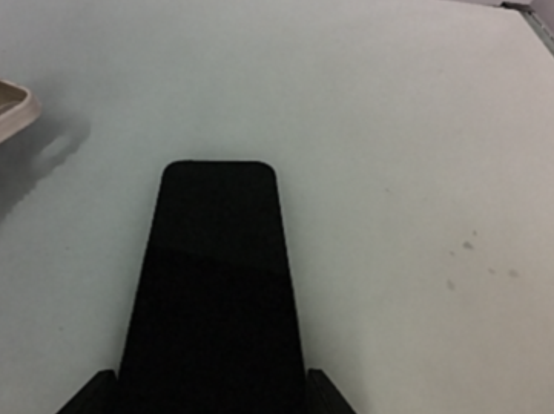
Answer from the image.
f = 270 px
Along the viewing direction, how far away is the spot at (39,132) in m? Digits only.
0.177
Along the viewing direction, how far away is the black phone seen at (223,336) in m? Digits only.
0.109
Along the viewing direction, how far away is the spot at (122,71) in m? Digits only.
0.229
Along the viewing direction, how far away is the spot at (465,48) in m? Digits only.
0.346
